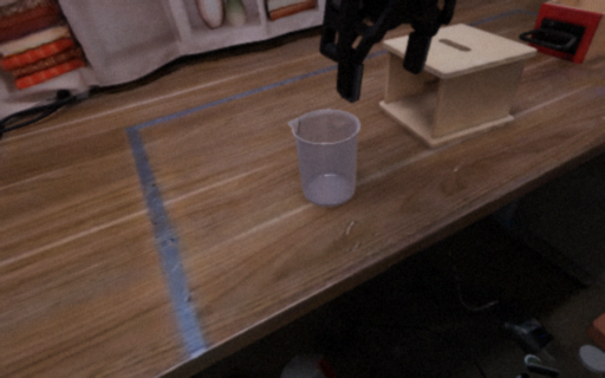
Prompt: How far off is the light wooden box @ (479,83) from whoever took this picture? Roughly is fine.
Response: 47 cm.

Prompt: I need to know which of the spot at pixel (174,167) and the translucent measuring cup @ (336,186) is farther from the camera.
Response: The spot at pixel (174,167).

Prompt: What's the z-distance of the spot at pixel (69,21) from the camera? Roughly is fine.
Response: 65 cm.

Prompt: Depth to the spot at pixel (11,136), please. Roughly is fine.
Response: 64 cm.

